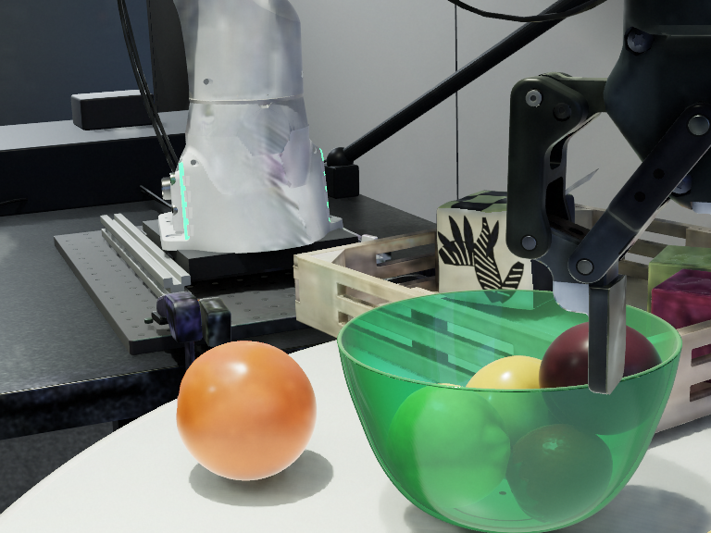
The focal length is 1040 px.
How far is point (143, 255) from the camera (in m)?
1.028
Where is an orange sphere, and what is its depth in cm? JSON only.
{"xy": [234, 418], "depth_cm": 49.8}
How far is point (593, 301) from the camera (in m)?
0.337
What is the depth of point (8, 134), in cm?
167.2
